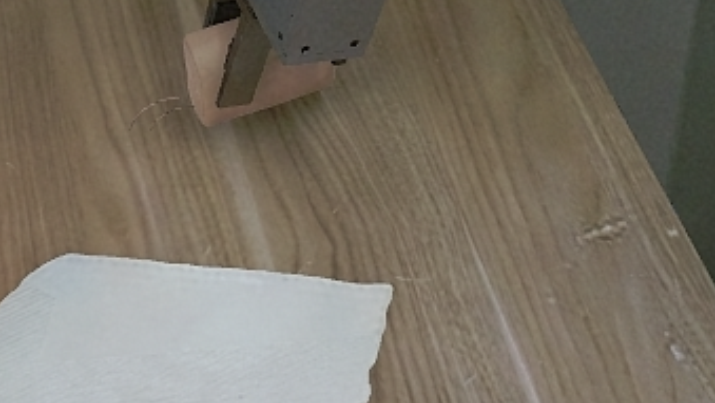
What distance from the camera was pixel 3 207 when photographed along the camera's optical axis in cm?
87.2

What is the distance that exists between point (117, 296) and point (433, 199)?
7.13 inches

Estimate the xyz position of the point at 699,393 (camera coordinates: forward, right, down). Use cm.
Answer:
(77.5, 16.4, 9.3)

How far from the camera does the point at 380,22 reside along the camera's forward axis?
965 mm

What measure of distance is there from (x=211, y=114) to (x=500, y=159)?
163 millimetres

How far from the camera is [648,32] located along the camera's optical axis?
153.7 cm

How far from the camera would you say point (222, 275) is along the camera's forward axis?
0.831m

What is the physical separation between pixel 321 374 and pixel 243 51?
17.4 centimetres

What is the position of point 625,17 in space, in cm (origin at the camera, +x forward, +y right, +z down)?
(151.5, 25.0, -17.2)

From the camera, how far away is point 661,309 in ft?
2.659

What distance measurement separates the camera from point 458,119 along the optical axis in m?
0.907

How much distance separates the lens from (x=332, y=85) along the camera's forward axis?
3.049ft

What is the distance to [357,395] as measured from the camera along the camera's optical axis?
776 mm

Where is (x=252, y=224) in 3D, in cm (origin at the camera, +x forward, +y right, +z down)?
(85.7, -5.8, 1.3)

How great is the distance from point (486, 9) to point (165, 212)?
0.799 ft

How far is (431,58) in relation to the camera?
94.2 centimetres
